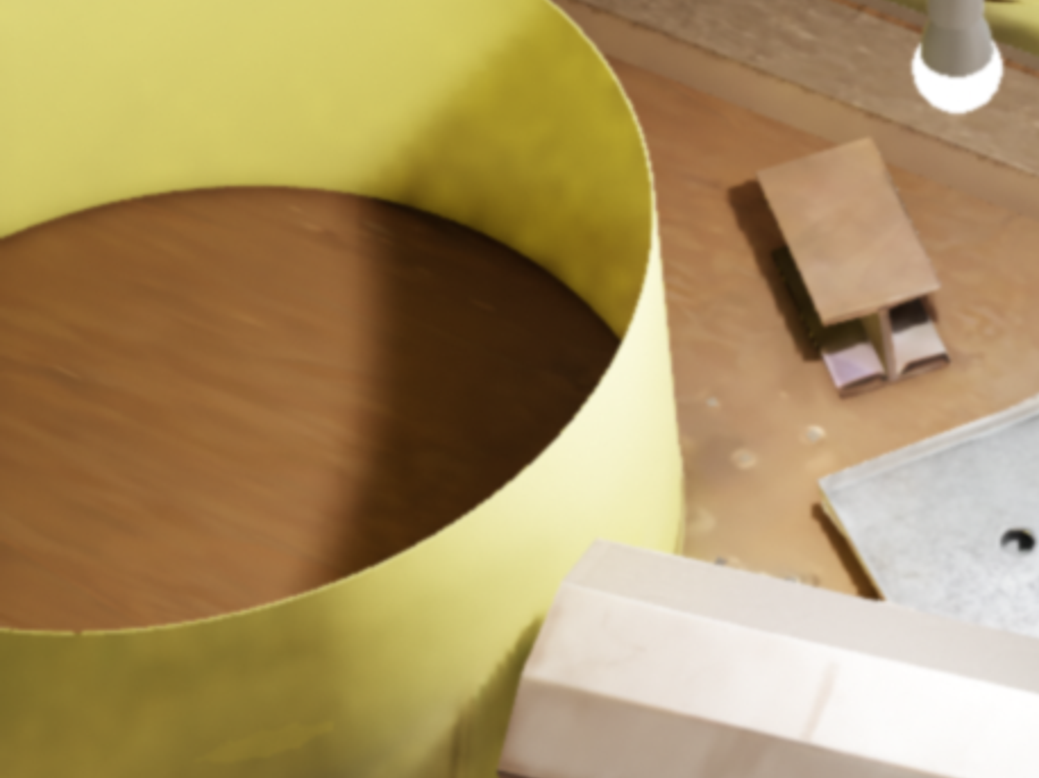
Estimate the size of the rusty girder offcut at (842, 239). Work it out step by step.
Actual span ≈ 19.5 cm
Opposite edges: (803, 156), (907, 378)
Apparent span = √((907 − 803)² + (378 − 156)²) = 245 px
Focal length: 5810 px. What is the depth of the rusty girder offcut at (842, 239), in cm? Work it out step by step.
Distance = focal length × actual span ÷ apparent span = 5810 × 19.5 ÷ 245 = 462.4 cm
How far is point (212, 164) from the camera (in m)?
4.691
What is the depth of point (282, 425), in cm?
453.3
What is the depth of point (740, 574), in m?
4.107
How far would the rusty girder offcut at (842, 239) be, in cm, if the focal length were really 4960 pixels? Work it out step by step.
Distance = focal length × actual span ÷ apparent span = 4960 × 19.5 ÷ 245 = 394.8 cm
